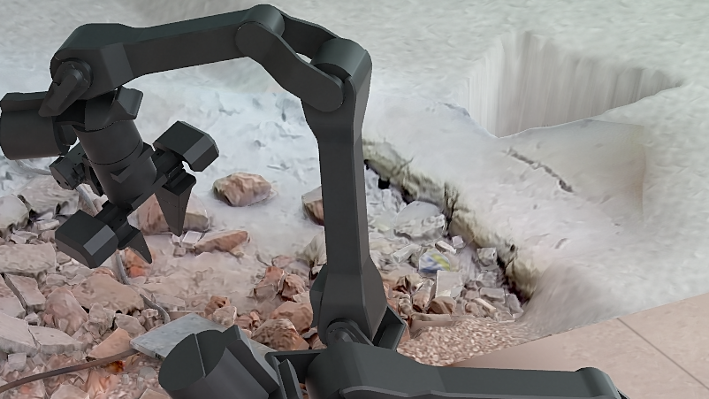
**Question:** Would you say the surface at (177,127) is behind the surface at (317,213), depth-wise, from the camera's view?
[A] Yes
[B] No
**Answer:** [B]

**Question:** Please report the distance between the lens and the surface at (210,322).
[A] 5.59 meters
[B] 2.73 meters
**Answer:** [B]

**Question:** what is distance between the surface at (177,127) and the surface at (210,322)
[A] 0.20 meters
[B] 0.40 meters
[C] 0.14 meters
[D] 0.28 meters
**Answer:** [D]

